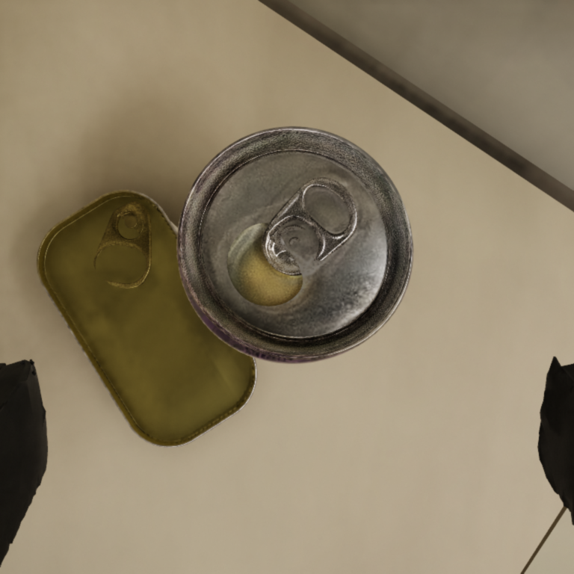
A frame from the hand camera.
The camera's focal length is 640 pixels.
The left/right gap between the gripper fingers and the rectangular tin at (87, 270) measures 8.1 cm left.
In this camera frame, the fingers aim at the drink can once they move up.
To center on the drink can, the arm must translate right.
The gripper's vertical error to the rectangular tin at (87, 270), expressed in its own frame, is 2.6 cm down.
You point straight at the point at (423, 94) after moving 6.4 cm right and 3.2 cm up.
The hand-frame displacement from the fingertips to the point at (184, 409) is 4.2 cm left, 7.5 cm down and 11.1 cm forward.
